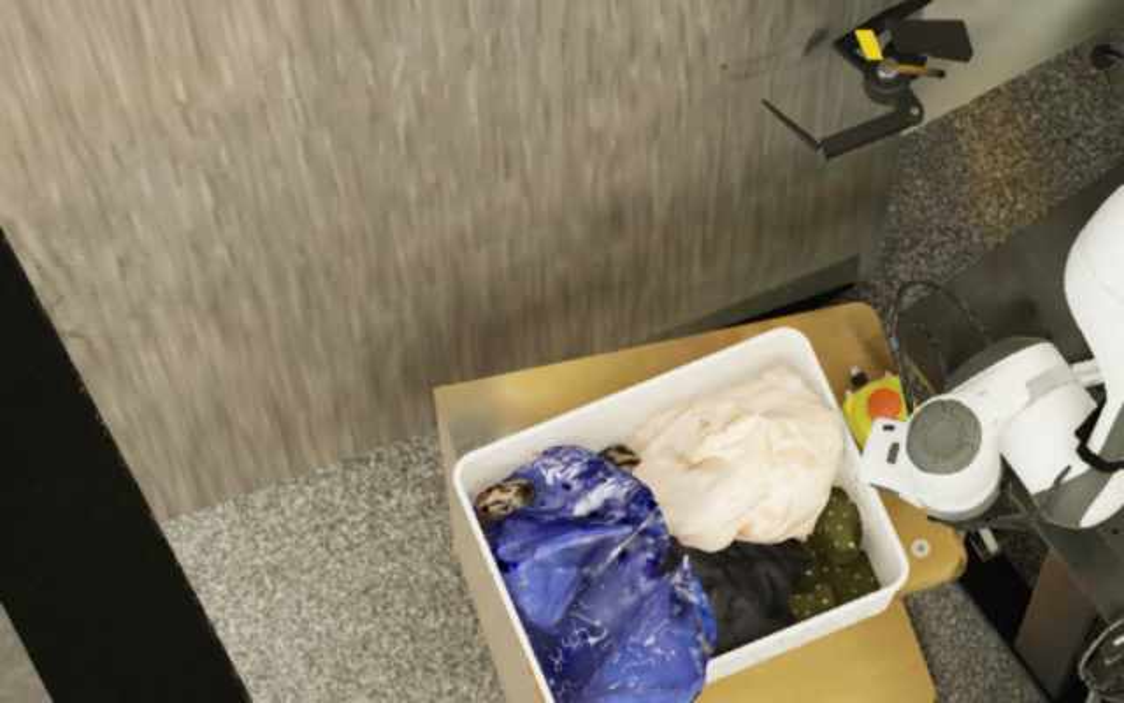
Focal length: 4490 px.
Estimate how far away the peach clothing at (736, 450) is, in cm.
465.5
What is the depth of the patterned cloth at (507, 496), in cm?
441.6
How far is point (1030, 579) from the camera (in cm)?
524.6
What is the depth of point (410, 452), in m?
5.300
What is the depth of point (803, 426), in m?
4.413
